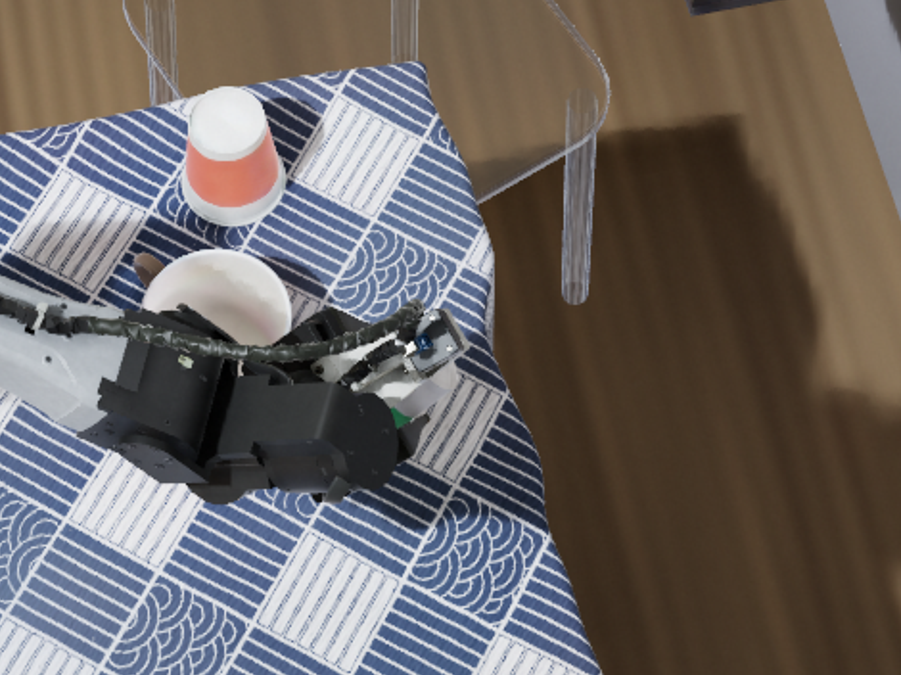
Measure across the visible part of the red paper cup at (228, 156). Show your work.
Physical span ≈ 6.9 cm
Endpoints: (186, 156), (279, 156)
Apparent span = 279 - 186 = 93 px
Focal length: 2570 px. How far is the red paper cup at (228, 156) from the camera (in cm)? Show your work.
Depth = focal length * physical span / apparent span = 2570 * 6.9 / 93 = 190.7 cm
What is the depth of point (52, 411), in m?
1.46
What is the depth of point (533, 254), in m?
2.72
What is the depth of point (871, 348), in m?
2.69
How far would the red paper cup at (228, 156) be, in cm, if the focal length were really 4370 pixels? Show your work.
Depth = focal length * physical span / apparent span = 4370 * 6.9 / 93 = 324.2 cm
